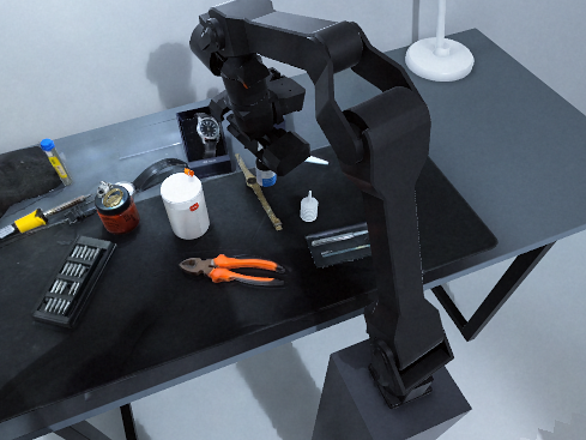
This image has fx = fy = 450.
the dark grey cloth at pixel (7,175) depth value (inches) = 32
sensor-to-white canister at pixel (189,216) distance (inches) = 28
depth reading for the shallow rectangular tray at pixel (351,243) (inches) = 30
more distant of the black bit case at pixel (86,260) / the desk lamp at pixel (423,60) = desk lamp
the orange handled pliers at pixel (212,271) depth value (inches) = 28
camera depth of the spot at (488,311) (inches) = 54
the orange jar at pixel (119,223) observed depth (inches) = 29
